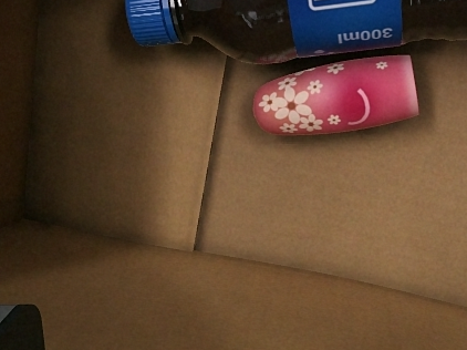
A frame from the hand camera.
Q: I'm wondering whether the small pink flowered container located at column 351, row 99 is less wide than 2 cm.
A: No
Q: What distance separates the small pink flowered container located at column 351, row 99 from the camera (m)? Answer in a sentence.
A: The small pink flowered container located at column 351, row 99 sits 0.294 m from the camera.
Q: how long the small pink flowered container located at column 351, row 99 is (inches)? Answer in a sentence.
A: In the real world, the longest dimension of the small pink flowered container located at column 351, row 99 is about 3.0 in.
